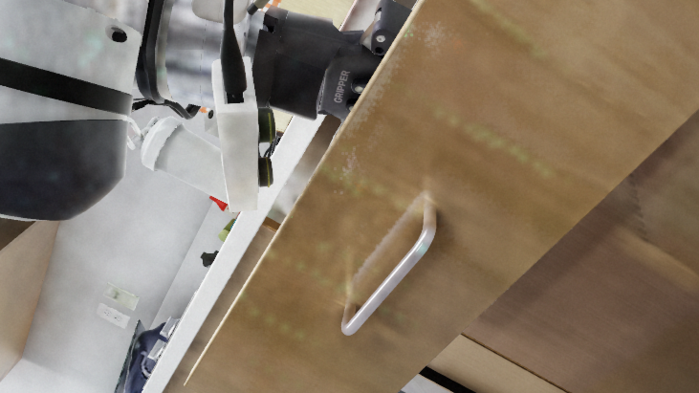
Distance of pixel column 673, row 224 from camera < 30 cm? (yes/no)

no

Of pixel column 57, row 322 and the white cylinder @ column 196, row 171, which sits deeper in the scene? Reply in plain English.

In terms of distance to the camera, between pixel column 57, row 322 and the white cylinder @ column 196, row 171 the larger belongs to pixel column 57, row 322.

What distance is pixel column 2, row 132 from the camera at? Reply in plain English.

Looking through the camera, pixel column 2, row 132 is about 22.9 cm away.

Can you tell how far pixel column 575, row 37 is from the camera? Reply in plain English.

Judging by eye, pixel column 575, row 37 is 25.4 cm from the camera.

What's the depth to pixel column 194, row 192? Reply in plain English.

Pixel column 194, row 192 is at a depth of 141.9 cm.

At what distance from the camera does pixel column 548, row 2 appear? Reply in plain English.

Pixel column 548, row 2 appears at a camera distance of 24.8 cm.

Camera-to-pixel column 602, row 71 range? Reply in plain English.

In this image, the depth of pixel column 602, row 71 is roughly 26.0 cm.

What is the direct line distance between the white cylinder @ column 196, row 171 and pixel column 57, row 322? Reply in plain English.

The real-world distance between the white cylinder @ column 196, row 171 and pixel column 57, row 322 is approximately 134.2 cm.

